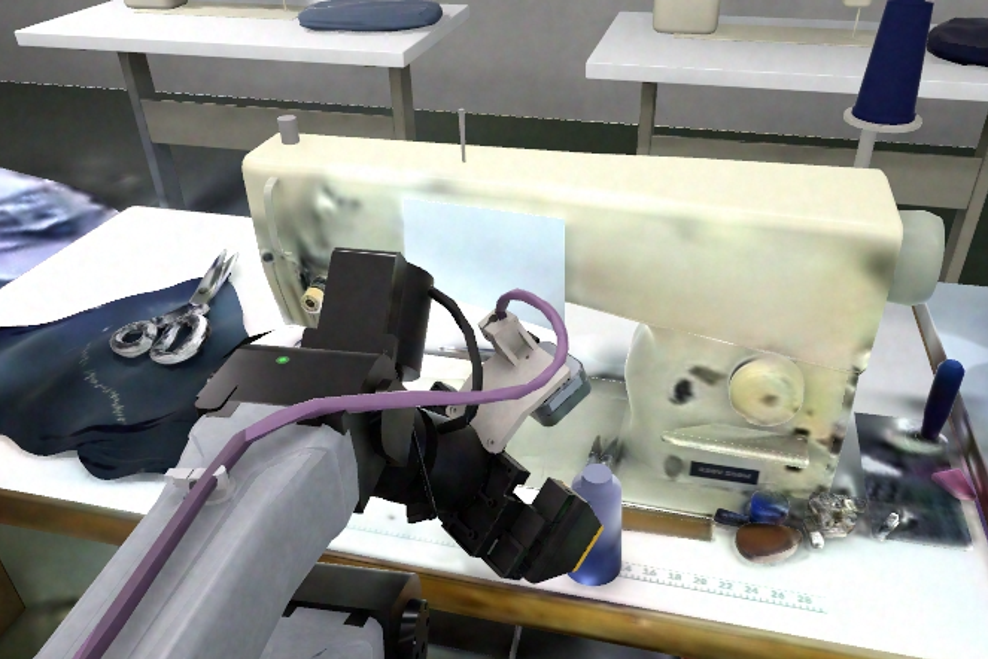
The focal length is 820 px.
For this image, determine the depth of the sewing machine lever. Give it in centimeters.
67.4 centimetres
Please compare the cream sewing machine dial and the navy cone at 909,36 and say which is nearer to the camera.
The cream sewing machine dial
How broad is the cream sewing machine dial (centimeters)?
5.7 centimetres
